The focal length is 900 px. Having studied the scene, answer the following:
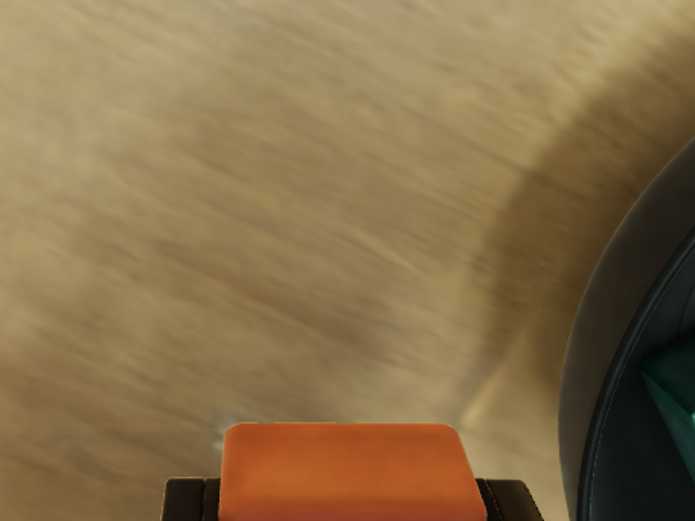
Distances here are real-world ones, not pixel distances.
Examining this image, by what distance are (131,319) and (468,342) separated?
0.082 metres

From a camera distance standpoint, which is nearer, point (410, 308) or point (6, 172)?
point (6, 172)

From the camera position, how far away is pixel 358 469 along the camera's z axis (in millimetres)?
99

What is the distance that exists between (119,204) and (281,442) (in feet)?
0.374

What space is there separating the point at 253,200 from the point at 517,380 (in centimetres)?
8.1

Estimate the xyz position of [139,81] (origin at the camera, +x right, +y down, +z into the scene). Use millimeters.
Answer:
(-46, -40, 194)

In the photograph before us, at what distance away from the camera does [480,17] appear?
198mm

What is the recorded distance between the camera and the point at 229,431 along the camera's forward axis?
4.16 inches

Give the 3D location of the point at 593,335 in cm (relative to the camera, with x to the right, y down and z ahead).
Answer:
(4.5, 1.4, 16.8)

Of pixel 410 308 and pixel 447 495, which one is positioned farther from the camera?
pixel 410 308

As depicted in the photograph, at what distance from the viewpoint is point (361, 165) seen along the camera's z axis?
0.206 m

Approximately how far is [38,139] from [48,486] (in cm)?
9.1

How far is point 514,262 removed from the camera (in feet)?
0.714

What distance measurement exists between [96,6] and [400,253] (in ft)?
0.290

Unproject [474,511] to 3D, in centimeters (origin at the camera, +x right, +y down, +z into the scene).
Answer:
(1.3, 2.6, 9.5)

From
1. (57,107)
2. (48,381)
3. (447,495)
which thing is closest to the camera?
(447,495)

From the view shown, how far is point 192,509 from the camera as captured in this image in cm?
9.9

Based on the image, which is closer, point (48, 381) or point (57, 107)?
point (57, 107)

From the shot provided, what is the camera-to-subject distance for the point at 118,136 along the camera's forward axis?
19.7 centimetres

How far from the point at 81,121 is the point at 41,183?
0.057 ft

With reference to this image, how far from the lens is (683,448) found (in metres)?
0.223

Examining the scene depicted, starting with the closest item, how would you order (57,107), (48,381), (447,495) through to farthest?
1. (447,495)
2. (57,107)
3. (48,381)

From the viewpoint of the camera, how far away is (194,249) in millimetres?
208
